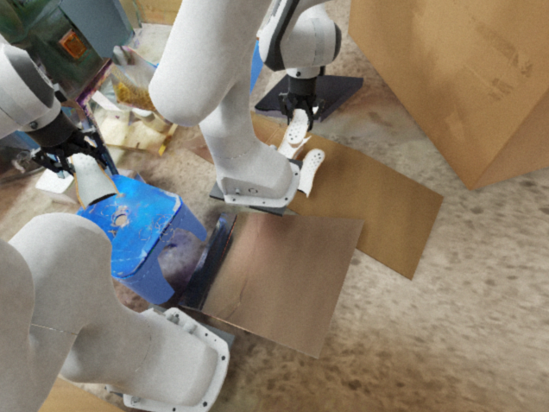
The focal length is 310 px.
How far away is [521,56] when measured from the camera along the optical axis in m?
0.682

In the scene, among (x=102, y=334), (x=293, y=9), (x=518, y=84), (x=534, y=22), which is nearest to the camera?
(x=102, y=334)

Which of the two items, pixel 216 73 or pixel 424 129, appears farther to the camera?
pixel 424 129

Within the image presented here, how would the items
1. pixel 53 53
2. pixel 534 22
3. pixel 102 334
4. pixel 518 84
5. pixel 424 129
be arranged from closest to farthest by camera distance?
pixel 102 334 < pixel 534 22 < pixel 518 84 < pixel 53 53 < pixel 424 129

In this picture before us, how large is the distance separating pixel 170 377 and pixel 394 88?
47.52 inches

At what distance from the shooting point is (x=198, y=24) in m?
0.416

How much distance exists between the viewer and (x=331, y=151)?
3.615 ft

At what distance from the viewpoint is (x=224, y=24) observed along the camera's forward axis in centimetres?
40.5

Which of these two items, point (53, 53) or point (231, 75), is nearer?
point (231, 75)

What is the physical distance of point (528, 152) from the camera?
0.863m

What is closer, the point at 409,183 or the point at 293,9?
the point at 293,9

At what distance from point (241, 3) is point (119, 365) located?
0.507 m

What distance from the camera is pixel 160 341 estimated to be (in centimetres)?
52.6

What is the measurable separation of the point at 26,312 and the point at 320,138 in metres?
1.021

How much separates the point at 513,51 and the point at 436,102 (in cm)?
30.3

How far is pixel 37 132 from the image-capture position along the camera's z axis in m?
0.559

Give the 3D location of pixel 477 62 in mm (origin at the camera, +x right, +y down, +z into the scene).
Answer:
(524, -369, 799)

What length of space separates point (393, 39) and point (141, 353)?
123.2cm

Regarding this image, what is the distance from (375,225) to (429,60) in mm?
547

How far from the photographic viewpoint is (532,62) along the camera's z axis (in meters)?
0.664

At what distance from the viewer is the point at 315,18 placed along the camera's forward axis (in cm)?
66.8

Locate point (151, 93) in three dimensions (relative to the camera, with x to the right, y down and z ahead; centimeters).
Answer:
(-19.2, -17.6, 48.5)

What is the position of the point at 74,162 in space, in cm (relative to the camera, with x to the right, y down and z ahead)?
(-45.1, -9.8, 70.2)
